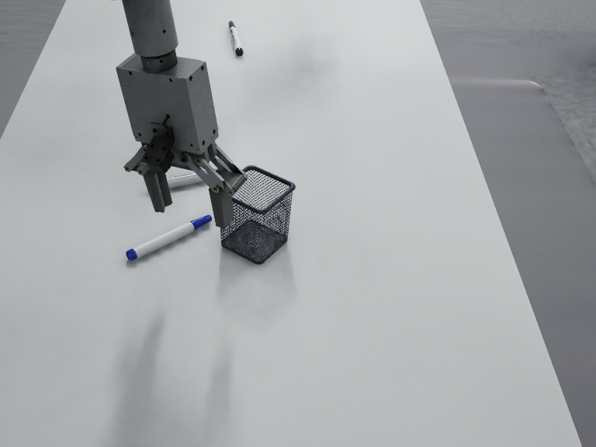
The black mesh pen holder near 264,244 is at a depth of 1.1 m.
The camera sees point 231,29 at a depth of 1.6 m.
A string stretched from point 430,94 to the black mesh pen holder near 264,244 would measure 0.5 m.
The segment joining point 341,81 and point 435,267 has a length of 0.5 m.
